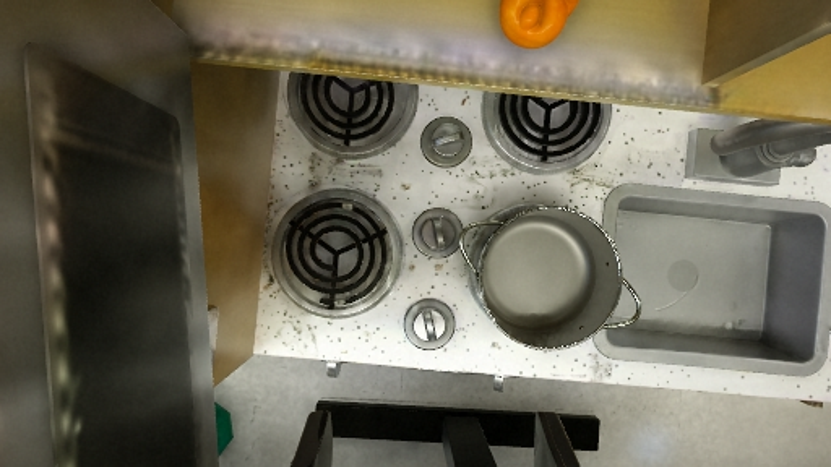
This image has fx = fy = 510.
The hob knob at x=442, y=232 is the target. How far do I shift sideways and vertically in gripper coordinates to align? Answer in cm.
right: 2.1, down: 2.1
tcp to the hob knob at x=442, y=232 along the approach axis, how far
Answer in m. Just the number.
0.351
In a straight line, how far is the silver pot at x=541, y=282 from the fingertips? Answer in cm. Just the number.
37.1
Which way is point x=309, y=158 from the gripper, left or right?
left
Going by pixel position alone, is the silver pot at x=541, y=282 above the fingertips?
yes
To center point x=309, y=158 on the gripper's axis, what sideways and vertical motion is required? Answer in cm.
left: 11.5, up: 5.0
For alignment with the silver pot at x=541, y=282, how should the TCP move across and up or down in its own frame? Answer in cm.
right: 12.2, down: 7.1
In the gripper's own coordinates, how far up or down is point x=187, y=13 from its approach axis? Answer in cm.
up: 15.4
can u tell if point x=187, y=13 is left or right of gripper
left
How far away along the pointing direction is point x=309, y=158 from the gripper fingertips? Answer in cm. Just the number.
38.7
